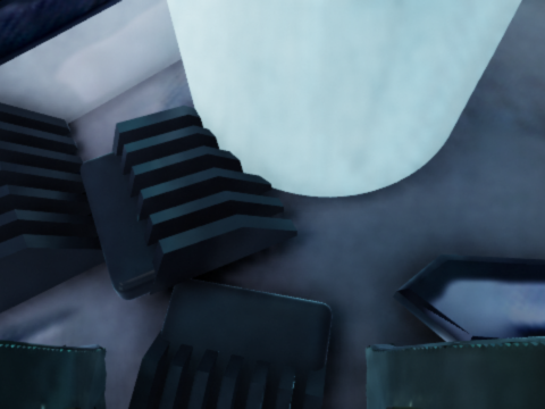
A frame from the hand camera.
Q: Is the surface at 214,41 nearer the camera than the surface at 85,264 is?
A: Yep.
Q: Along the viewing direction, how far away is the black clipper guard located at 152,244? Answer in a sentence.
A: The depth at the black clipper guard located at 152,244 is 9.8 centimetres.
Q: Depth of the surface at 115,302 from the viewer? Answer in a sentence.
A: The distance from the camera to the surface at 115,302 is 10.8 centimetres.
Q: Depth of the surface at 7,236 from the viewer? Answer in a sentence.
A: Seen from the camera, the surface at 7,236 lies at a depth of 9.6 centimetres.
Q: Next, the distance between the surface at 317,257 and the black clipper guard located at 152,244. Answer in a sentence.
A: Between the surface at 317,257 and the black clipper guard located at 152,244, the distance is 3.7 centimetres.
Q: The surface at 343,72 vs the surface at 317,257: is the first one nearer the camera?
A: Yep.
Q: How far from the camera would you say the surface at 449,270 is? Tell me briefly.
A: The surface at 449,270 sits 9.7 centimetres from the camera.
